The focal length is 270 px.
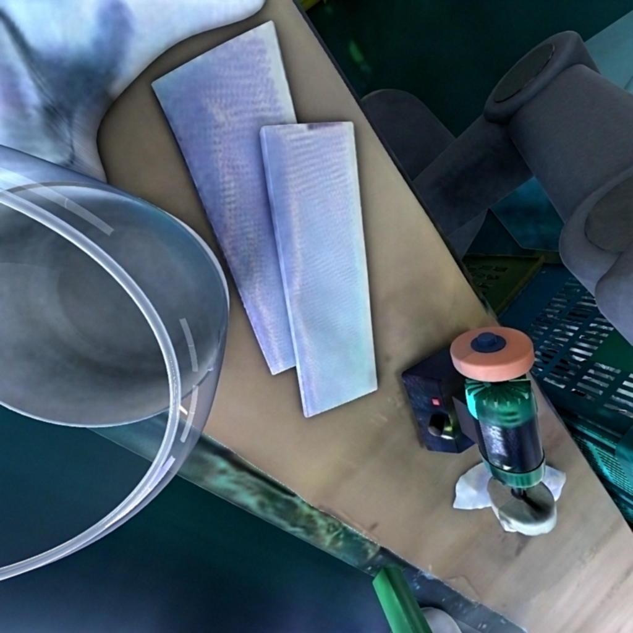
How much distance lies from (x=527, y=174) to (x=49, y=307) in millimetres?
816

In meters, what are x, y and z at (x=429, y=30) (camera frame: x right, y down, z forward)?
(0.406, -1.024, 0.978)

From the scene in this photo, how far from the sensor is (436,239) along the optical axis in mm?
342

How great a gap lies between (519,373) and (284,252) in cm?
25.0

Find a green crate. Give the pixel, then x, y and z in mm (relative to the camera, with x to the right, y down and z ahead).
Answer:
[606,424], at (546, 204, 514)

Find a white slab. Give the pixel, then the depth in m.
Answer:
(336,267), 0.294 m

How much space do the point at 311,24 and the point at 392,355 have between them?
0.357m

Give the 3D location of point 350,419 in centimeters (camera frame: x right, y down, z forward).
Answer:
(4.6, 13.9, 36.8)

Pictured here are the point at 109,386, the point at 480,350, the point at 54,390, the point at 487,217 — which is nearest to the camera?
the point at 54,390

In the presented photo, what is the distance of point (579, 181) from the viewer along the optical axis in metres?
0.336

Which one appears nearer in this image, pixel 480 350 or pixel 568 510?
pixel 480 350

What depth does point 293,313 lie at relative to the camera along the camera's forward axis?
0.940 ft

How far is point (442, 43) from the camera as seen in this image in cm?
100.1

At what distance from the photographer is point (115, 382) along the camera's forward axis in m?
0.249

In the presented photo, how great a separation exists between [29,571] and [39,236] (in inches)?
14.35

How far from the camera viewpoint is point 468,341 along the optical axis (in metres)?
0.300

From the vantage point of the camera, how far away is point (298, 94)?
0.260 metres

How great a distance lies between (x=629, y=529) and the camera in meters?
0.719

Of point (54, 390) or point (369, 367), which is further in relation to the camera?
point (369, 367)
